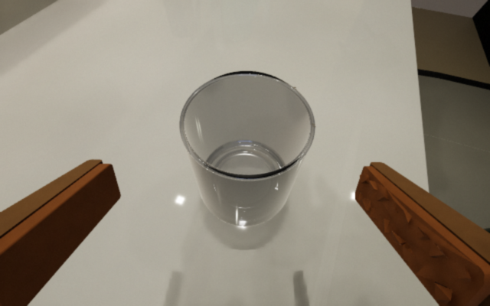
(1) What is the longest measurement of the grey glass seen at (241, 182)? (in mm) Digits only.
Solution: 99
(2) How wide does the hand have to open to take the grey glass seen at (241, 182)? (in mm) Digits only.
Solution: 66
